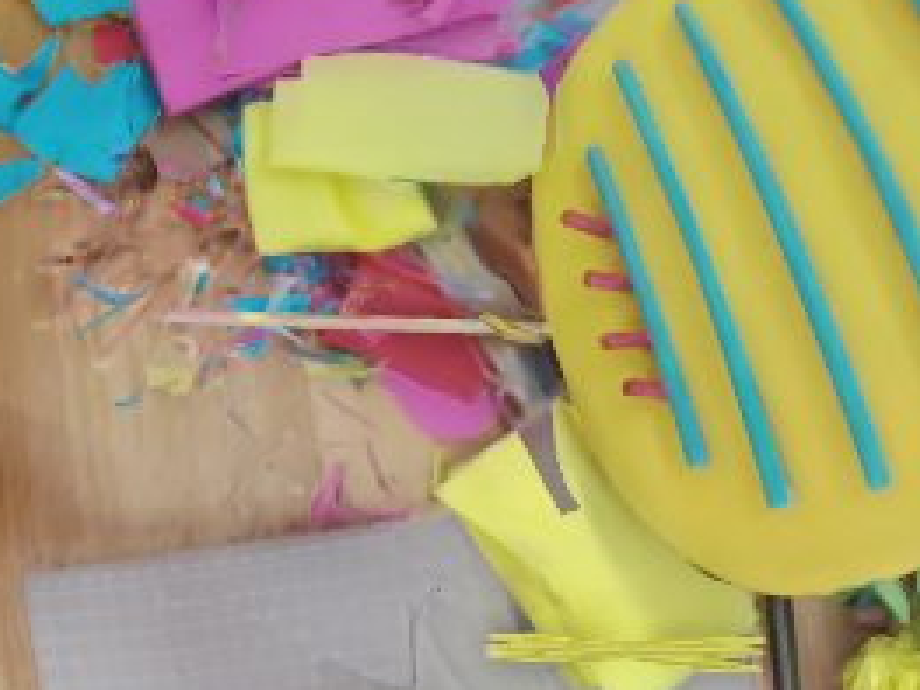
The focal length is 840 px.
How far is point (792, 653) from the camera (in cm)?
28.8
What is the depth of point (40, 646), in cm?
31.7
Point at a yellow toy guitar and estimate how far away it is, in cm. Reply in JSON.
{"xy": [778, 173], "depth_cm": 24.6}
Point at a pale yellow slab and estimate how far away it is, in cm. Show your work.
Location: (383, 124)
Edges: (273, 108), (544, 127)
Span in pixels = √((544 − 273)² + (127 − 108)²) = 272 px
Physical span ≈ 11.3 cm
Depth = focal length × physical span / span in pixels = 840 × 11.3 / 272 = 34.9 cm
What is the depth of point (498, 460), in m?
0.324
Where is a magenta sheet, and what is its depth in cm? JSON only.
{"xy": [180, 43], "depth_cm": 36.8}
